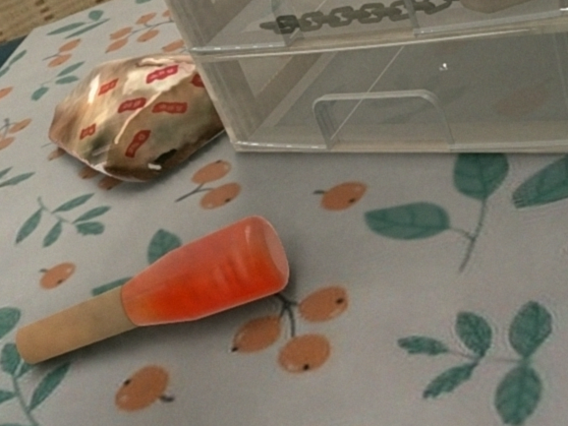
Query: Does the point at x=3, y=377 appear closer to the camera than the point at x=318, y=413 in this picture?
Result: nope
Query: Estimate, in the real 3D scene, the distance from the point at x=318, y=413 to the point at x=3, y=377.
Result: 17.1 cm
Query: What's the camera depth reading for the point at x=491, y=332?
Result: 30.7 cm
